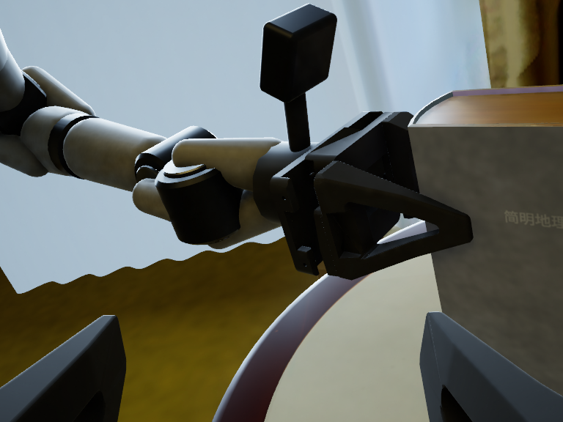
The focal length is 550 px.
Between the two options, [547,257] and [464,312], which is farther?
[464,312]

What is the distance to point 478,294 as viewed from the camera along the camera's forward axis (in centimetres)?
28.7

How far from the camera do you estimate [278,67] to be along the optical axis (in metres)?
0.299

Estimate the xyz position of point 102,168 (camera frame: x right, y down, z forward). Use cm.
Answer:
(-15.6, -3.7, 48.4)

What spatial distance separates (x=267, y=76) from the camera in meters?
0.308

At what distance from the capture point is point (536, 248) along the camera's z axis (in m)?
0.251

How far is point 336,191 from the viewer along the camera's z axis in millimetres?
287

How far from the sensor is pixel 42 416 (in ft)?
0.254

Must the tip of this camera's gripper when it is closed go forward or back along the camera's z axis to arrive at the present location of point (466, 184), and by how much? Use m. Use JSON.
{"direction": "forward", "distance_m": 0.144}

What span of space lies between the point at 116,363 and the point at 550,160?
0.190 metres

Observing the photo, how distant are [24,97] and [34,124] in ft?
0.135

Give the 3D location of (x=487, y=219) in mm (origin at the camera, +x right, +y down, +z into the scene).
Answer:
(97, 4, 259)

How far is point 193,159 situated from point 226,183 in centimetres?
2.7

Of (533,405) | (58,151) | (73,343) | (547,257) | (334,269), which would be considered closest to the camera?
(533,405)

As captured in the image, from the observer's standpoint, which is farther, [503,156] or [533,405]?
[503,156]

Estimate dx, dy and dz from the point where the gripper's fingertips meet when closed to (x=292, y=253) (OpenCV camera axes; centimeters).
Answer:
(0.8, -0.1, 21.3)

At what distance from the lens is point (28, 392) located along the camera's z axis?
0.077 metres

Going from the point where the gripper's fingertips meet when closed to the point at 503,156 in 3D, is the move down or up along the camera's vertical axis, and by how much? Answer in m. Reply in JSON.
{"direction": "up", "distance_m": 0.049}

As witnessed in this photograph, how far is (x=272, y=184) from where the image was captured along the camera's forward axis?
1.006ft

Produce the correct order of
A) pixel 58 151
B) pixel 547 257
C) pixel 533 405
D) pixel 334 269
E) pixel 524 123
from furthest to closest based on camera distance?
pixel 58 151 > pixel 334 269 > pixel 547 257 > pixel 524 123 > pixel 533 405

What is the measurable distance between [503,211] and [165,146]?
263 mm

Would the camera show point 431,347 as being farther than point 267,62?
No

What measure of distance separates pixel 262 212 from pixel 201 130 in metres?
0.114

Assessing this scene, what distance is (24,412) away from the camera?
0.072m

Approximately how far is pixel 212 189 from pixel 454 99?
16.6 centimetres

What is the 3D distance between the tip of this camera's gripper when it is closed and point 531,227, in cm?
17.6

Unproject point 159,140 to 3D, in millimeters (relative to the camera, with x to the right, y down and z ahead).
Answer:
(-102, -59, 465)
